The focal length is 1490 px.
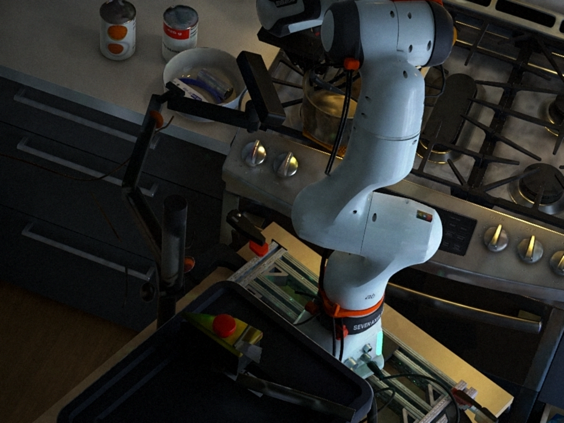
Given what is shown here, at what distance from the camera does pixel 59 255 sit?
12.040ft

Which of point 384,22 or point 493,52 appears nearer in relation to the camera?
point 384,22

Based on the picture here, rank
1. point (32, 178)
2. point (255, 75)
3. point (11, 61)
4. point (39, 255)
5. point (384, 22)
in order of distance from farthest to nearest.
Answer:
point (39, 255) → point (32, 178) → point (11, 61) → point (255, 75) → point (384, 22)

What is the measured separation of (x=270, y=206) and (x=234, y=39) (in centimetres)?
44.5

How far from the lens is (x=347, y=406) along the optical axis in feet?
8.220

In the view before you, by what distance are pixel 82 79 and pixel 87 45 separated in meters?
0.102

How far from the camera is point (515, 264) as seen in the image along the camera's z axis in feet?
9.700

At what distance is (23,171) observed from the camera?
3.470 metres

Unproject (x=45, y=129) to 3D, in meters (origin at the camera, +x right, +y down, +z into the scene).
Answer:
(-0.526, -0.182, 3.327)

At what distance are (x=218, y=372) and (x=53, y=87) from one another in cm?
94.2

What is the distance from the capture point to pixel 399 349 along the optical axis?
2.796m

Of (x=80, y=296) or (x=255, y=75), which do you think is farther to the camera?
(x=80, y=296)

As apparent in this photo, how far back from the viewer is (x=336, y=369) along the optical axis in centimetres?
254.5

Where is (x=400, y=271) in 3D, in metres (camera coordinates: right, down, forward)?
(0.248, 0.126, 3.130)

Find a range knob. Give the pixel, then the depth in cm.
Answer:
[251, 152], 303.3 cm

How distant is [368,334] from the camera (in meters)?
2.684

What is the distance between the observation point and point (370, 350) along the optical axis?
8.838 feet

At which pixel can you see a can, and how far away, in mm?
(115, 33), 3158 mm

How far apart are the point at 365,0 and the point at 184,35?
0.824 meters
